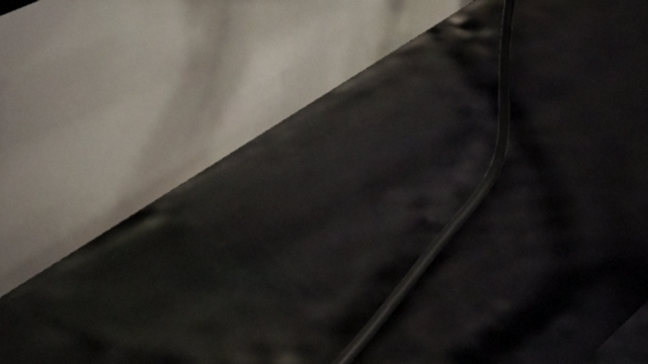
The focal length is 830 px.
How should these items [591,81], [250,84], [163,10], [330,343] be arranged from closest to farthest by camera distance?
[330,343] → [591,81] → [163,10] → [250,84]

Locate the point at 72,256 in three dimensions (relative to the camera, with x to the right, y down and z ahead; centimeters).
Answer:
(-8.9, 2.6, 29.1)

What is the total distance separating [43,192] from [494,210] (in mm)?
343

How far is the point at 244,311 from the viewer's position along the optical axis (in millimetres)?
268

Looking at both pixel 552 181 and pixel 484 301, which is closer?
pixel 484 301

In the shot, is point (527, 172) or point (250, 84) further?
point (250, 84)

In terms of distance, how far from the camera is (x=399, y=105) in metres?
0.328

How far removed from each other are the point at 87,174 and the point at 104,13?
113 mm

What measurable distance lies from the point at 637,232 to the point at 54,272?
0.651 feet

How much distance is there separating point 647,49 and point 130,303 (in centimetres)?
22.7

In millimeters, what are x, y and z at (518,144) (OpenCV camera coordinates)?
(72, -14, 307)

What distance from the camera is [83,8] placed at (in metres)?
0.482

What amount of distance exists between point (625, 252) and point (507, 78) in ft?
0.293

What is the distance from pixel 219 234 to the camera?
29.1 centimetres

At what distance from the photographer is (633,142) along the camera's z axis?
0.302 meters

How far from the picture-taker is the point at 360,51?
0.664 m

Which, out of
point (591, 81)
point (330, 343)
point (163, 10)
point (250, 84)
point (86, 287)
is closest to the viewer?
point (330, 343)

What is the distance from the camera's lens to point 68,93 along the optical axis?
505 mm

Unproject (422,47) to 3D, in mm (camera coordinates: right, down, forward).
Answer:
(42, -58, 352)

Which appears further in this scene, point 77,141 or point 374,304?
point 77,141

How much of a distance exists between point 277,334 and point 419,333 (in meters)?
0.044

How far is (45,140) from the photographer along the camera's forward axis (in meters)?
0.512

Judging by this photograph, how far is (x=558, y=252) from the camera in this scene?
272 millimetres
